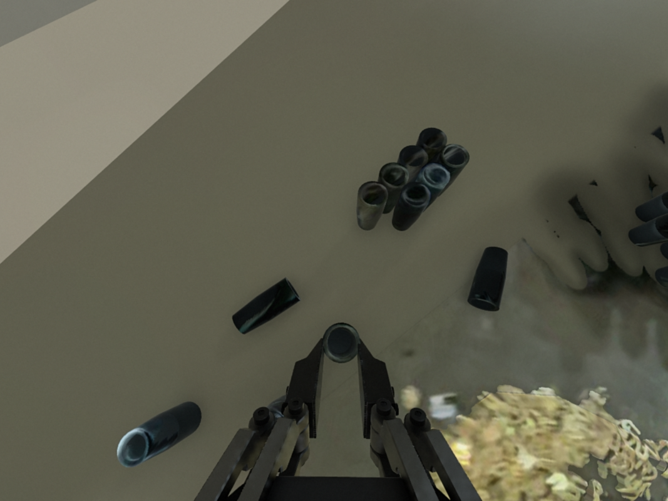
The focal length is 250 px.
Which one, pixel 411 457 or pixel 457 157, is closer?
pixel 411 457

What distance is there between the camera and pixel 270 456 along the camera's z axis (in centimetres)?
8.0

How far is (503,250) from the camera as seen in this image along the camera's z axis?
21.4 cm

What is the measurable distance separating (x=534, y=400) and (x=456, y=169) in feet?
0.629

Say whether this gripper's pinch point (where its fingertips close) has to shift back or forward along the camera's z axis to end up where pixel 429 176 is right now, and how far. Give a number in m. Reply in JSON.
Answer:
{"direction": "forward", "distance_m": 0.046}

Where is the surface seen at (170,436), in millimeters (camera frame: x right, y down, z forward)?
(-105, 120, 169)

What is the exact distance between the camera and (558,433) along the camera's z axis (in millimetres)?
183

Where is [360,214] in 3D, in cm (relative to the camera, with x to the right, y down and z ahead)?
(2.4, -3.1, 21.3)

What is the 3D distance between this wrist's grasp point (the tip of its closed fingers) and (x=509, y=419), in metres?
0.146

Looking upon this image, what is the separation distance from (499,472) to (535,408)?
5.4 cm

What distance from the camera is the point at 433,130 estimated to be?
0.700ft

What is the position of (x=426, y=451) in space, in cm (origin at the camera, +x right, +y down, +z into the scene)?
(3.2, 6.8, 8.5)

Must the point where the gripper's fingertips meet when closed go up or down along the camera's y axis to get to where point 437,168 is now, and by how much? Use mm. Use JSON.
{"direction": "up", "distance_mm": 128}

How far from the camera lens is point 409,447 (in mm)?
81

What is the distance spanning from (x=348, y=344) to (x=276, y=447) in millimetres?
108

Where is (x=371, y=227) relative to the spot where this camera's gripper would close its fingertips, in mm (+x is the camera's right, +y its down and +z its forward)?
(31, -82, 64)

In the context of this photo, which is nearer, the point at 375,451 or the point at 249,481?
the point at 249,481

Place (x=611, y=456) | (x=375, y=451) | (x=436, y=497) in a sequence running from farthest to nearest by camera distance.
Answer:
1. (x=611, y=456)
2. (x=375, y=451)
3. (x=436, y=497)

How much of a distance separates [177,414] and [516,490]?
244 mm

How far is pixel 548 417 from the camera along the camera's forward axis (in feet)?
0.610

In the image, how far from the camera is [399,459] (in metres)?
0.079

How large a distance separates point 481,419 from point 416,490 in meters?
0.161

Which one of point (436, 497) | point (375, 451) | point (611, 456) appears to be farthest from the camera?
point (611, 456)

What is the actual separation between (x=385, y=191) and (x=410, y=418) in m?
0.151

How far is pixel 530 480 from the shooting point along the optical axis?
0.175 metres

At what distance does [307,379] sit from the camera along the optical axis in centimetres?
12.3
